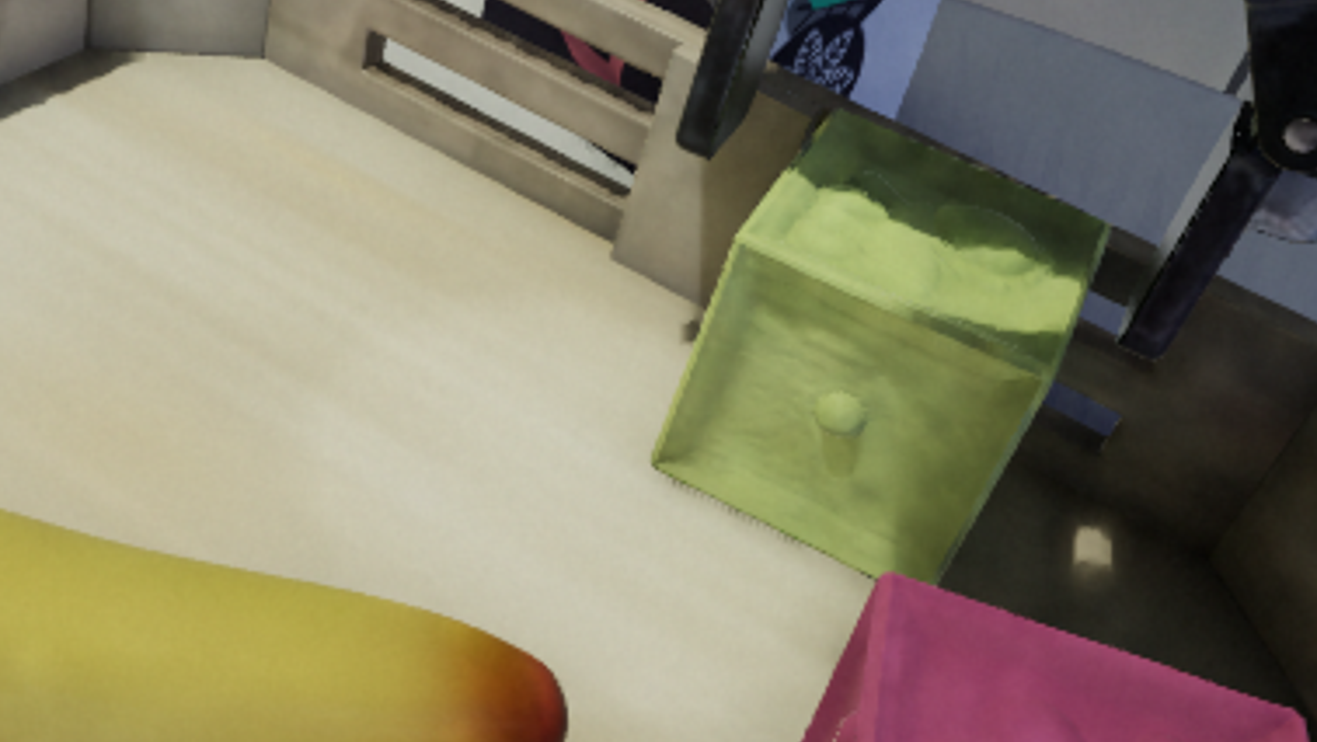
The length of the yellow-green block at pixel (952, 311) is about 74 millimeters.
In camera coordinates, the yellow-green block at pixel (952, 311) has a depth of 256 millimeters.
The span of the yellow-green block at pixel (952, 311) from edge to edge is 53 millimeters.
